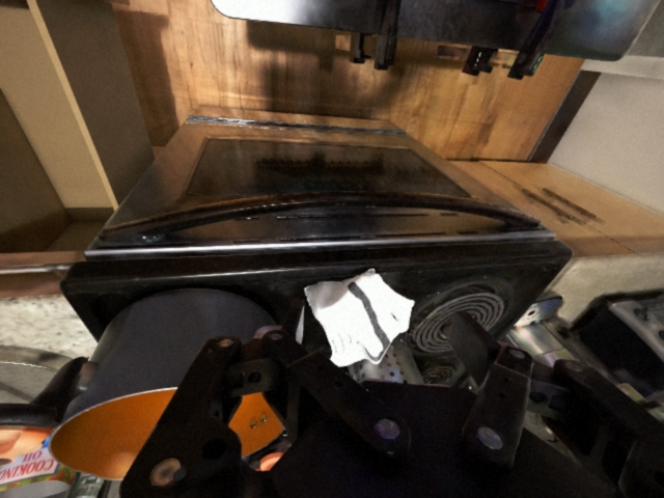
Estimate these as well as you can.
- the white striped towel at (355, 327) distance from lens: 34.0cm
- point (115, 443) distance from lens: 32.9cm
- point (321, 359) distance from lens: 9.1cm
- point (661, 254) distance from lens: 67.9cm
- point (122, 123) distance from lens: 52.6cm
